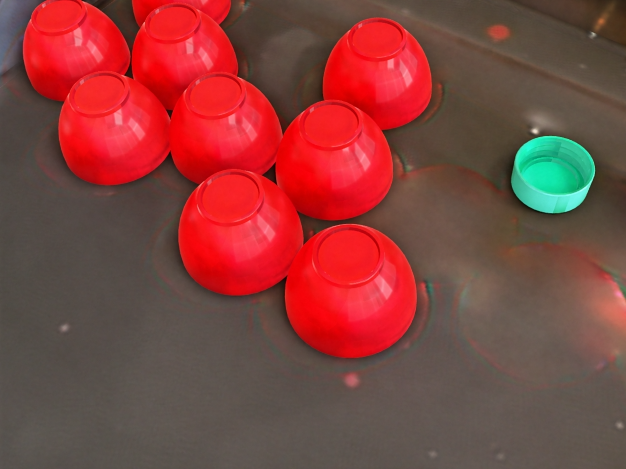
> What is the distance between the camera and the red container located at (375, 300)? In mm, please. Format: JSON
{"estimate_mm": 218}
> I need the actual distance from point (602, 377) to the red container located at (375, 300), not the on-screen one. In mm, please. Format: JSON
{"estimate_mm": 70}
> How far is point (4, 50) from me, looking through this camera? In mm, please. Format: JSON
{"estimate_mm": 309}
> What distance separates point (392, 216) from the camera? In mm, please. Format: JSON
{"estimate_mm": 259}
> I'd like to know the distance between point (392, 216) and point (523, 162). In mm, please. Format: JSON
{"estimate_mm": 51}
